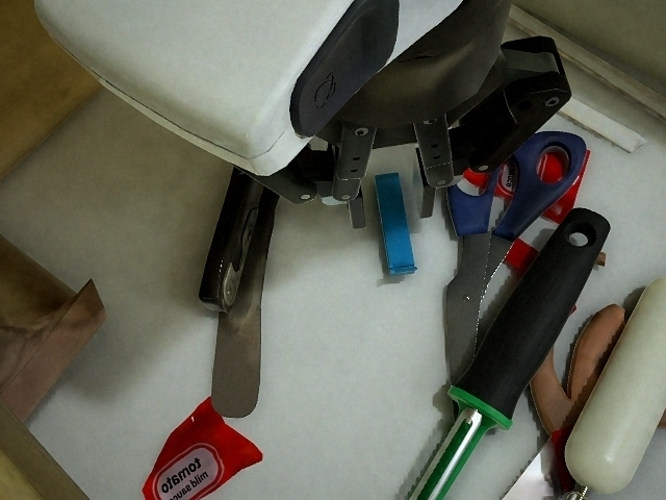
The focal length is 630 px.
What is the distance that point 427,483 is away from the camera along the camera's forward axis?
11.21 inches

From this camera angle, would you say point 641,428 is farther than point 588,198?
No

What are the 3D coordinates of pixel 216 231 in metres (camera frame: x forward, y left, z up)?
(0.319, 0.059, 0.009)

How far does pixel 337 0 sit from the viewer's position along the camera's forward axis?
11.0 cm

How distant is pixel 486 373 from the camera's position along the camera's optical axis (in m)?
0.284

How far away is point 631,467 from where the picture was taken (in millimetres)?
263

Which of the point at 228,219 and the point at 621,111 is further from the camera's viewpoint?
the point at 621,111

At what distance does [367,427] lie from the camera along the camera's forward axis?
0.302 m

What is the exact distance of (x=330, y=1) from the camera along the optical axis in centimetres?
11.0

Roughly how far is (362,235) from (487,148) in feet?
0.314

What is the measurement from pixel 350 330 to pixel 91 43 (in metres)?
0.221

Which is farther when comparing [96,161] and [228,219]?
[96,161]

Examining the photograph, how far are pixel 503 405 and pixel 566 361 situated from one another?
1.97 inches

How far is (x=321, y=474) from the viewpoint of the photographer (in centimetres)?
29.5

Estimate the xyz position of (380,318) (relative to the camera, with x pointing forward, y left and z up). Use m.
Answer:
(0.322, -0.024, -0.035)

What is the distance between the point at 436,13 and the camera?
0.135m

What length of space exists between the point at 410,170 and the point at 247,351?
0.134m
